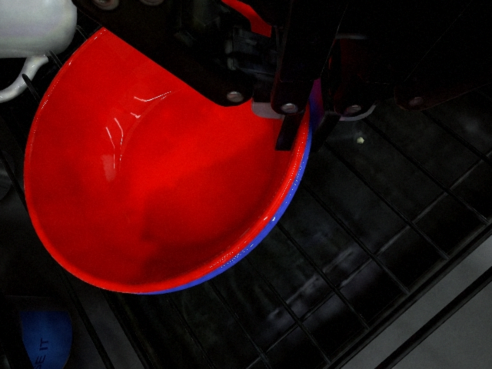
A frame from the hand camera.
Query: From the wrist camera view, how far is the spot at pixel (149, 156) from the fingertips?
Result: 8.9 centimeters.
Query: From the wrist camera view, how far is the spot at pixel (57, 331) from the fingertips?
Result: 23.7 centimeters.
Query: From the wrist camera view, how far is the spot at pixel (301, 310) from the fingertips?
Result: 11.8 centimeters.
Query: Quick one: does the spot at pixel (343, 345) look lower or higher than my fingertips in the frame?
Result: Lower.
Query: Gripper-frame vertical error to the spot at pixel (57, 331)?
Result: Down by 9.2 centimeters.
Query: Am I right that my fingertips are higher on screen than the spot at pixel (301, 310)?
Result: Yes.
